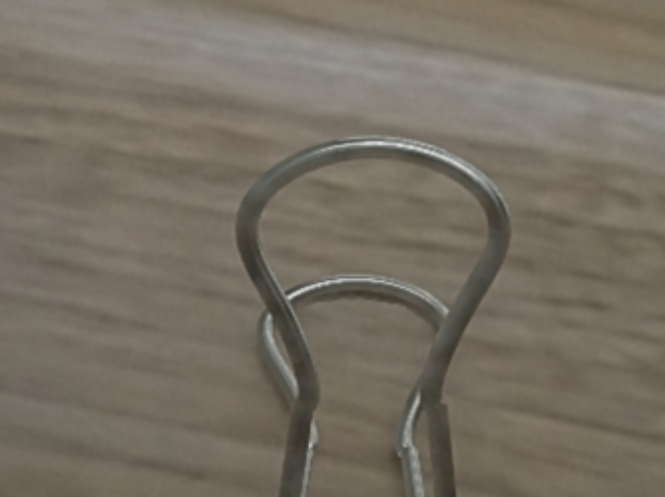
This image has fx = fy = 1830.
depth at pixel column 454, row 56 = 21.8cm.
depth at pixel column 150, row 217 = 20.5cm.
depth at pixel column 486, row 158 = 21.0cm.
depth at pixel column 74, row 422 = 19.1cm.
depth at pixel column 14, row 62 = 21.8cm.
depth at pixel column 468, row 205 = 20.6cm.
